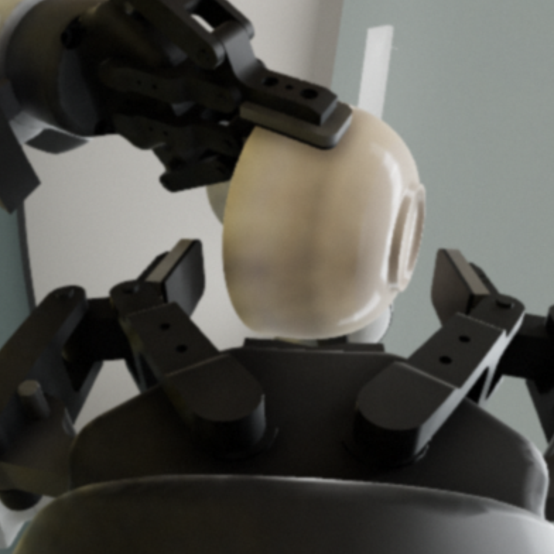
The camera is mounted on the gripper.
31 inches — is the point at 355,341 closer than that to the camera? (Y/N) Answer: Y.
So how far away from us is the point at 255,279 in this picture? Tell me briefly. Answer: 5.9 inches from the camera.
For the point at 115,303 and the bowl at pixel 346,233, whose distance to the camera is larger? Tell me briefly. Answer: The bowl at pixel 346,233.
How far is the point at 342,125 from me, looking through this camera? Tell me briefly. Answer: Looks like 5.4 inches.
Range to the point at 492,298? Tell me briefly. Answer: The point at 492,298 sits about 4.0 inches away.
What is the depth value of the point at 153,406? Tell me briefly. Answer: Roughly 2.8 inches from the viewpoint.
